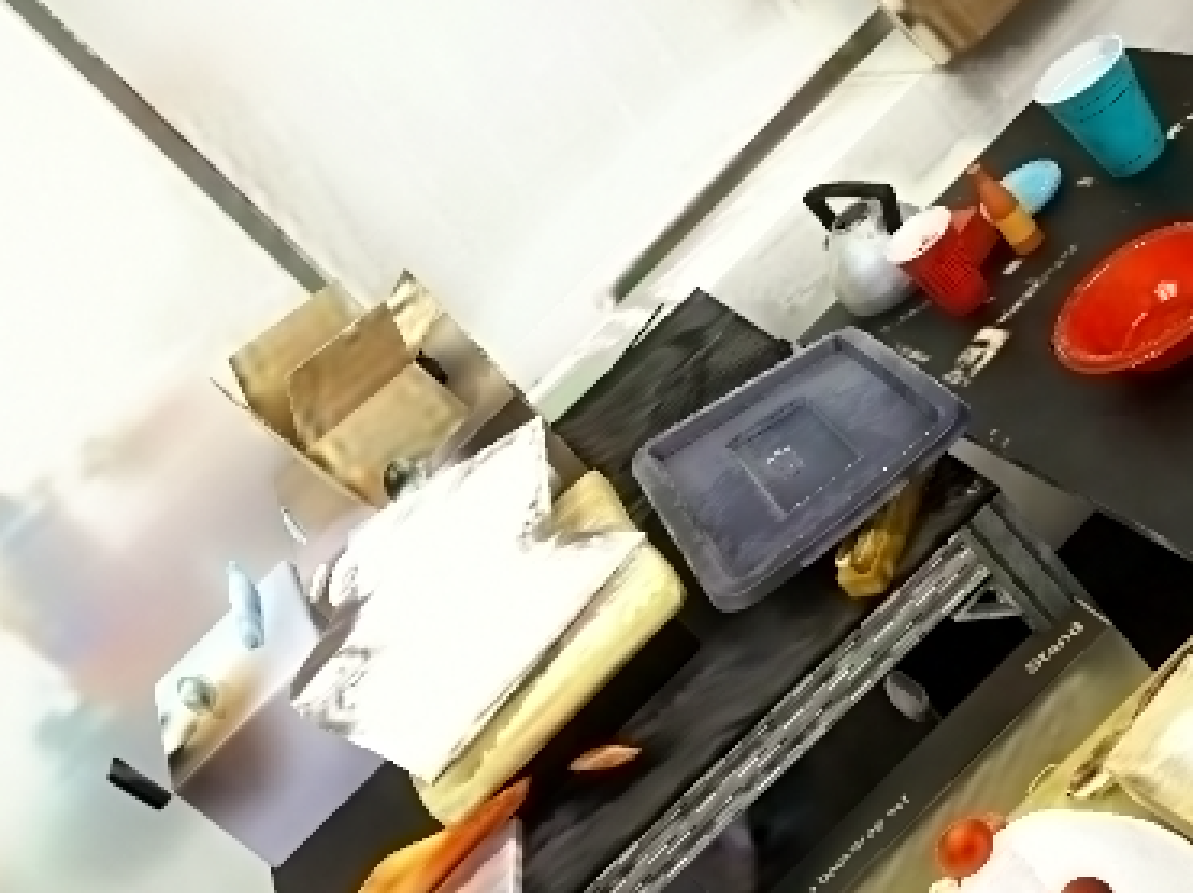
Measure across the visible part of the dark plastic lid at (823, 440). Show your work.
Physical span ~ 26.1 cm
Edges: (674, 540), (925, 373)
Span in pixels = sqrt((925 - 674)**2 + (540 - 373)**2) = 301 px
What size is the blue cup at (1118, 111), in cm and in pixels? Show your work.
Physical span ~ 14.1 cm
Edges: (1062, 55), (1160, 153)
Span in pixels = sqrt((1160 - 1062)**2 + (153 - 55)**2) = 139 px
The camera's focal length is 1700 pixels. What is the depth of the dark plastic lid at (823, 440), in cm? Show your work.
Distance = focal length * physical span / span in pixels = 1700 * 26.1 / 301 = 147.4 cm
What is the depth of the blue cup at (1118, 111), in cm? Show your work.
Distance = focal length * physical span / span in pixels = 1700 * 14.1 / 139 = 172.4 cm
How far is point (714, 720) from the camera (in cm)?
140.0
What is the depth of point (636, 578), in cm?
143.1
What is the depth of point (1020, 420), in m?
1.56
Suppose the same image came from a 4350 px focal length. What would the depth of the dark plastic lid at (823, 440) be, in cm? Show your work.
Distance = focal length * physical span / span in pixels = 4350 * 26.1 / 301 = 377.2 cm
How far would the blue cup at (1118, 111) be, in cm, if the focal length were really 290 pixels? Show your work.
Distance = focal length * physical span / span in pixels = 290 * 14.1 / 139 = 29.4 cm
